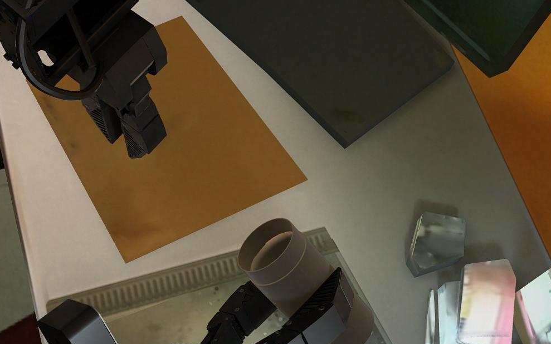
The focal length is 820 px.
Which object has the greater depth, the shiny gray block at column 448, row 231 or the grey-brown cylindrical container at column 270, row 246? The shiny gray block
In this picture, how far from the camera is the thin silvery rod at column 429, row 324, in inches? About 31.3 inches
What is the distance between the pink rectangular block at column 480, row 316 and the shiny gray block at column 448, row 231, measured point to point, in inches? About 3.5 inches
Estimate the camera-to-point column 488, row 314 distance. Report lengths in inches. About 30.4 inches
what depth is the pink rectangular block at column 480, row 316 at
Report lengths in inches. About 30.3 inches
